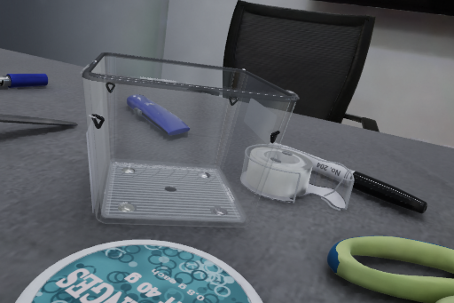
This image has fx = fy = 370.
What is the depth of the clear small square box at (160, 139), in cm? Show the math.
True span: about 9.1 cm
Edges: (86, 137), (280, 144)
Apparent span = sqrt((280 - 86)^2 + (144 - 137)^2) = 194 px
Distance from the camera = focal length * true span / apparent span = 370 * 9.1 / 194 = 17.4 cm
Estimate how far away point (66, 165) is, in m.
0.257
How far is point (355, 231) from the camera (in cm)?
22.4
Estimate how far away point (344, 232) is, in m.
0.220
